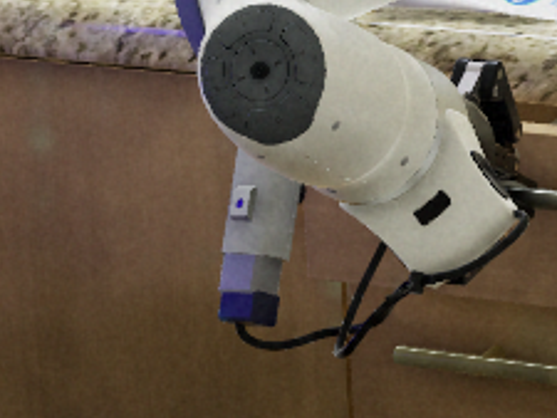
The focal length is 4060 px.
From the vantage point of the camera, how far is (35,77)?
8.521ft

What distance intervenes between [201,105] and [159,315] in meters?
0.150

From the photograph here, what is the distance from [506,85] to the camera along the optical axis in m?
2.309

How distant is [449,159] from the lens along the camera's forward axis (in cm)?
216.2

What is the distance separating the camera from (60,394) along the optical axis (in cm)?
266.2

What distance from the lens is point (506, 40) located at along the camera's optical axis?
2.411 metres

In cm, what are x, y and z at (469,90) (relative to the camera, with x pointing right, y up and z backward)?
(10.7, 6.7, -229.0)

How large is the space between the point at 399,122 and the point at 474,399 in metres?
0.435

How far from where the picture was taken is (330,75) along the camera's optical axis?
6.732 feet

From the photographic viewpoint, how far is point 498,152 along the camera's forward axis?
230.0 cm

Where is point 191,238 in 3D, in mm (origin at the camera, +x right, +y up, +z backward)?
(-55, -19, -2577)

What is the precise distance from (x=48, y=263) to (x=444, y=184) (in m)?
0.532

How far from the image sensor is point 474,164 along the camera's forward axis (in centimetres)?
216.0

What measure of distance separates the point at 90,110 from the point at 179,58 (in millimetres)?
94

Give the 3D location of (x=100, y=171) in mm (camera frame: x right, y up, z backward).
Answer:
(-114, 24, -2595)

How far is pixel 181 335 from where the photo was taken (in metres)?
2.603
